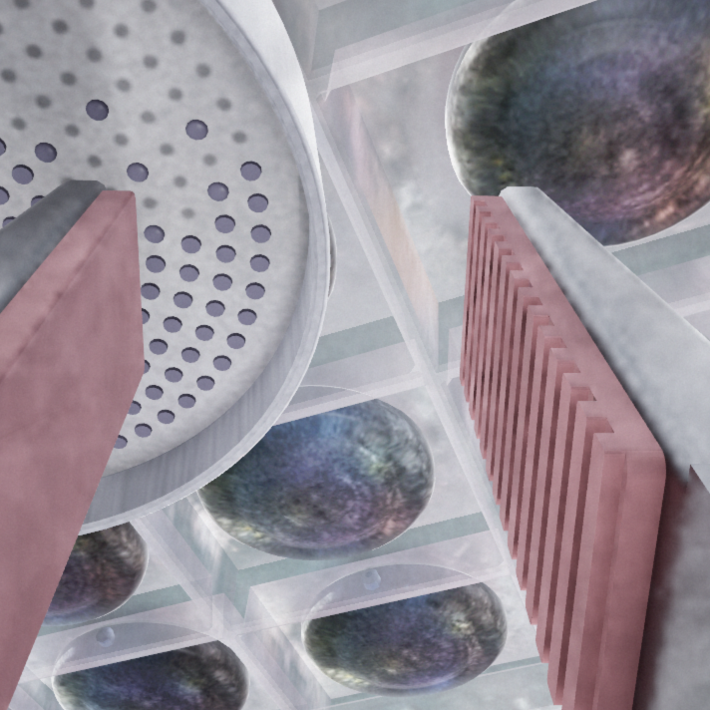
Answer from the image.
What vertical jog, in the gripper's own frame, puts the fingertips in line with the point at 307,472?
About 59mm down.
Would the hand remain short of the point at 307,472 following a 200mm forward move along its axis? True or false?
false
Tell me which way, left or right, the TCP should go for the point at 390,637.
Right!
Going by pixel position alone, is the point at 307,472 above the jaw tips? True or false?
False.
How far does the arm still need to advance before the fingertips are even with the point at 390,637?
90mm ahead.
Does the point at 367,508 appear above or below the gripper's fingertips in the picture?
The point at 367,508 appears below the gripper's fingertips in the picture.
